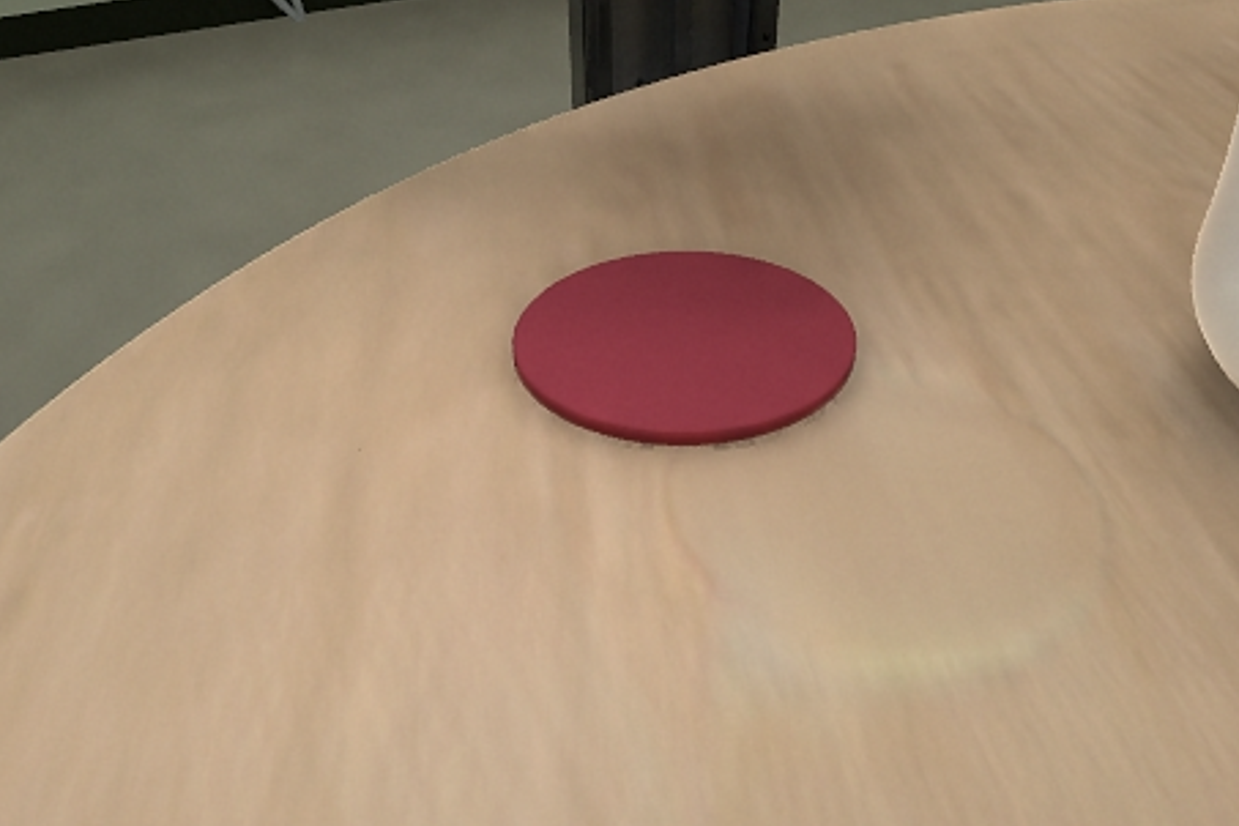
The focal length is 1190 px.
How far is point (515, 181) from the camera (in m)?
0.42
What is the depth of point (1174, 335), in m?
0.32
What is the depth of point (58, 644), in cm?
25.7
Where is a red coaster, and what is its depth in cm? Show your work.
Pixel: (660, 329)
Edge pixels: (511, 348), (855, 348)
Size in the image = 855 - 511 = 344 px
Actual size ≈ 9.1 cm
Distance from the camera = focal length * actual size / size in the image = 1190 * 9.1 / 344 = 31.5 cm
